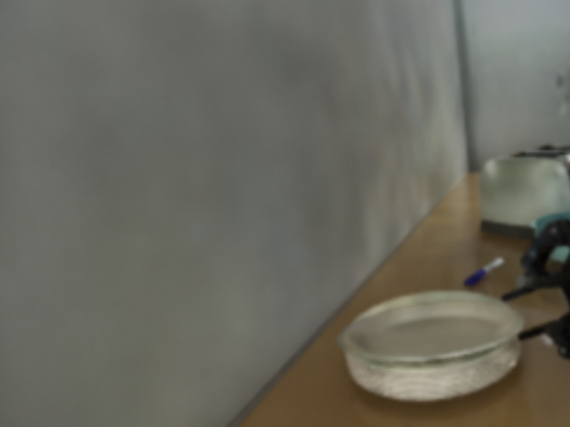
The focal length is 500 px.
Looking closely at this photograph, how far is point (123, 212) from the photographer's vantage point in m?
0.537

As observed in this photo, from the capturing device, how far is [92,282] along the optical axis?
0.504 metres

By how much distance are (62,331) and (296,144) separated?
1.538ft

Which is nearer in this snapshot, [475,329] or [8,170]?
[8,170]

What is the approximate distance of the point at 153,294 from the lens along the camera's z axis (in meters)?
0.563

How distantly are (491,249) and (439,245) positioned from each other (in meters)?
0.134

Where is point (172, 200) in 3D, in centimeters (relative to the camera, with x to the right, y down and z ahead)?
(-11.3, -1.4, 59.4)

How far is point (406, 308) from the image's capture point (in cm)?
67.5

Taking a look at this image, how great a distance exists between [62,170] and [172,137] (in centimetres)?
13.9

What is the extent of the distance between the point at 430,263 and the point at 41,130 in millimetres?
734

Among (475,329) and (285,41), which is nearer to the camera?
(475,329)

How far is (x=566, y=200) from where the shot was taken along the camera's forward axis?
3.015 feet

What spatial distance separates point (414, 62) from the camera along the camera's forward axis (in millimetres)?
1530

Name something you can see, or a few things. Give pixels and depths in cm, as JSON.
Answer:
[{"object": "plate", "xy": [390, 334], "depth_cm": 62.3}, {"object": "stacked plates", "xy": [374, 381], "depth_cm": 55.6}]

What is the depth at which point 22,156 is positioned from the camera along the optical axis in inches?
18.04

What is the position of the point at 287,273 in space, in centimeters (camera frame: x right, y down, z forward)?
(1.2, 9.2, 79.2)

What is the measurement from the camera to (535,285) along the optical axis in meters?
0.426

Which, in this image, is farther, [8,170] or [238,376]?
[238,376]
